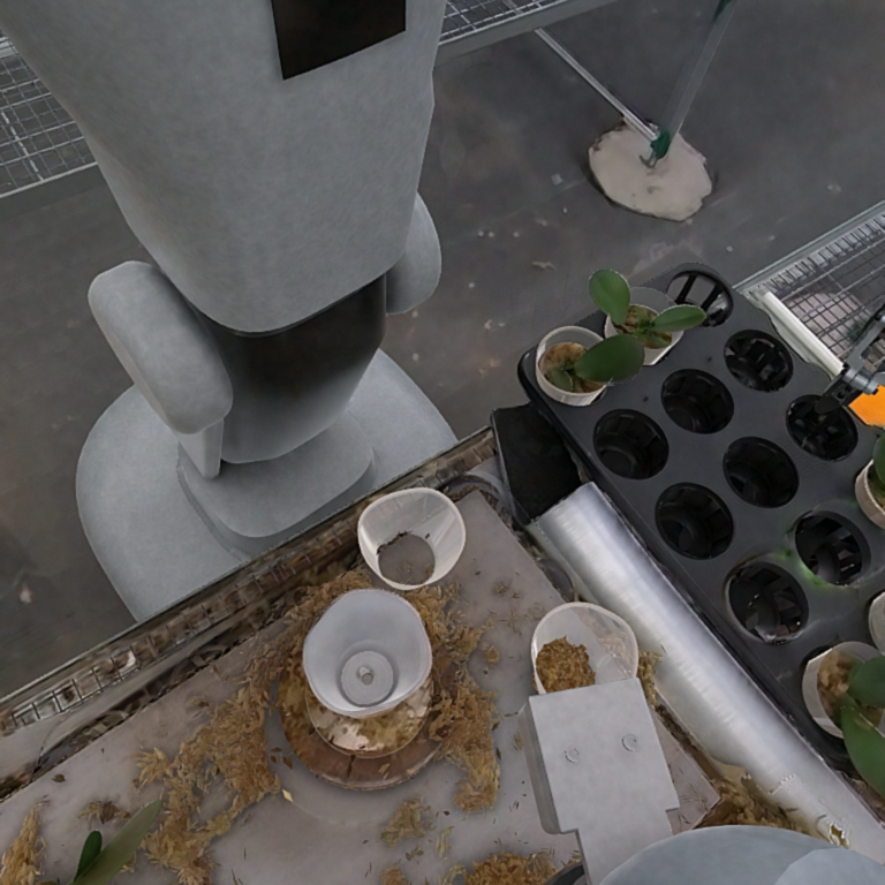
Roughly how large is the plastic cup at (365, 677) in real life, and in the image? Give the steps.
True size: about 3.7 cm
Edges: (343, 689), (390, 665)
Size in the image = sqrt((390 - 343)^2 + (689 - 665)^2) = 53 px
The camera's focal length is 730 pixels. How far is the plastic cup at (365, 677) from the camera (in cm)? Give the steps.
Depth = focal length * true size / size in the image = 730 * 3.7 / 53 = 51.0 cm
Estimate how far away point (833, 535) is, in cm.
69.9
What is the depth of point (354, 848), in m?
0.497
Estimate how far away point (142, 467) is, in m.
1.076
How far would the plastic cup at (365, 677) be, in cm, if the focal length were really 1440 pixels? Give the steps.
Depth = focal length * true size / size in the image = 1440 * 3.7 / 53 = 100.5 cm
